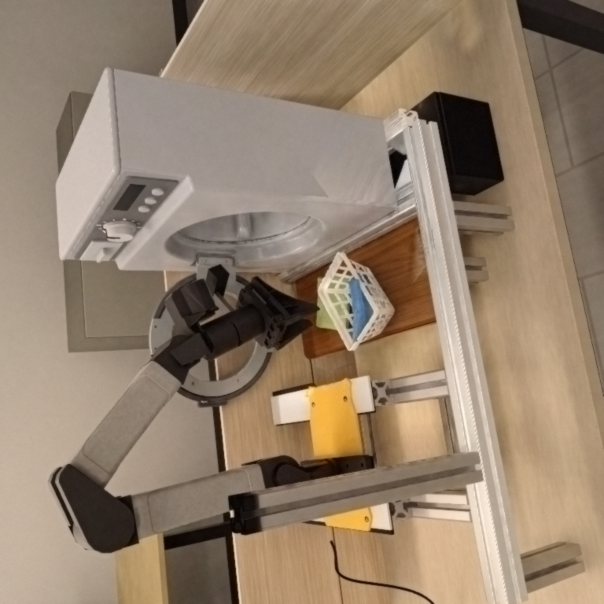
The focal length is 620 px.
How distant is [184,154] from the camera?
0.80m

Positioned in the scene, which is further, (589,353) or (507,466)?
(507,466)

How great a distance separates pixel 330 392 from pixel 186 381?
0.882ft

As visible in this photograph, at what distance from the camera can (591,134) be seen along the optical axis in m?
1.67

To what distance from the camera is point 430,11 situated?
109.6 centimetres

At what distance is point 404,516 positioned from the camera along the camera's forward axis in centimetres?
94.6

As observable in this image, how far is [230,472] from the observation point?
2.968 ft

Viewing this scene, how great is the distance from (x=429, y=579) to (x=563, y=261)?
652 millimetres

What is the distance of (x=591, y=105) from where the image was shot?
166.8cm

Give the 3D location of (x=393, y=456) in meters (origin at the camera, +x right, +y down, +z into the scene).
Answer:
(0.186, 0.313, 1.251)

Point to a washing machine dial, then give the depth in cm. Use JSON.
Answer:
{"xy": [119, 230], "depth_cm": 90.7}

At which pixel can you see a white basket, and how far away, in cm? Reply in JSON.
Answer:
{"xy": [383, 304], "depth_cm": 106.1}

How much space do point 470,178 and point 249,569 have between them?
79.0 cm

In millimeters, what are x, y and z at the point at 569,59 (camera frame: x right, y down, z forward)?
(748, -678, 1724)

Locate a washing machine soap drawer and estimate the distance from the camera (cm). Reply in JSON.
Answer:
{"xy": [95, 247], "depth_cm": 99.5}

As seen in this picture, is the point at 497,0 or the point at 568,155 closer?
the point at 497,0

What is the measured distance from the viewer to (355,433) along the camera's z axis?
3.197 ft

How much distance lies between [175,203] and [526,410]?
2.039 ft

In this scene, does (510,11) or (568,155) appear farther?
(568,155)

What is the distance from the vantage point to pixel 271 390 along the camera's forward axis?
123.9cm
